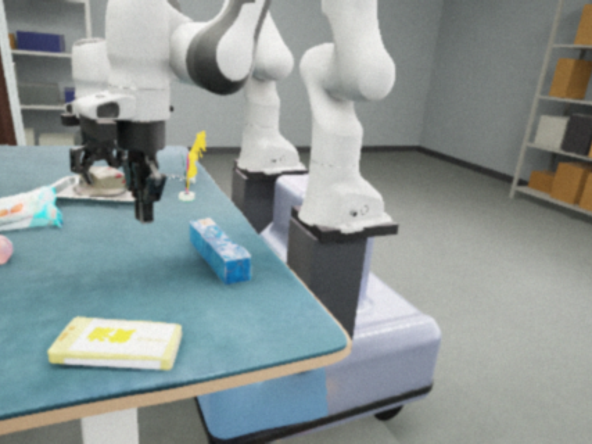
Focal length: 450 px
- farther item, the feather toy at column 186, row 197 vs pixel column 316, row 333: feather toy at column 186, row 197
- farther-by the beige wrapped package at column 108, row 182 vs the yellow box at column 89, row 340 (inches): 21
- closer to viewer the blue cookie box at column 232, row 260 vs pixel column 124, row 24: pixel column 124, row 24
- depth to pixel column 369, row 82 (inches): 33
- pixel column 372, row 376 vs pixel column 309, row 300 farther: pixel column 372, row 376
